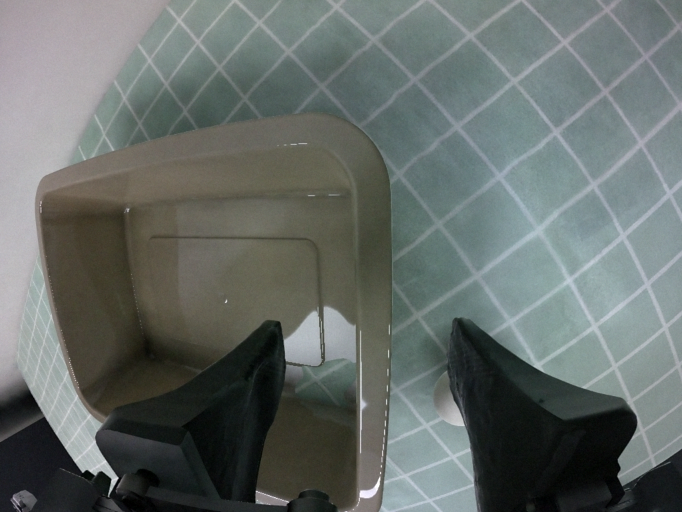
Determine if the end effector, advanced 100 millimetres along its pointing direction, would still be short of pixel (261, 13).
Yes
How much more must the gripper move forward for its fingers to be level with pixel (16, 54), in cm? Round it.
10 centimetres
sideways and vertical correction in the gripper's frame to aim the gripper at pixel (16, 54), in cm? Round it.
Left by 28 centimetres, then up by 17 centimetres
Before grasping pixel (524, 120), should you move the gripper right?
Yes
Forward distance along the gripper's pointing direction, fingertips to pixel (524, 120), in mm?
101 millimetres
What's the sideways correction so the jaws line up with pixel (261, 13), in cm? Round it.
Left by 8 centimetres
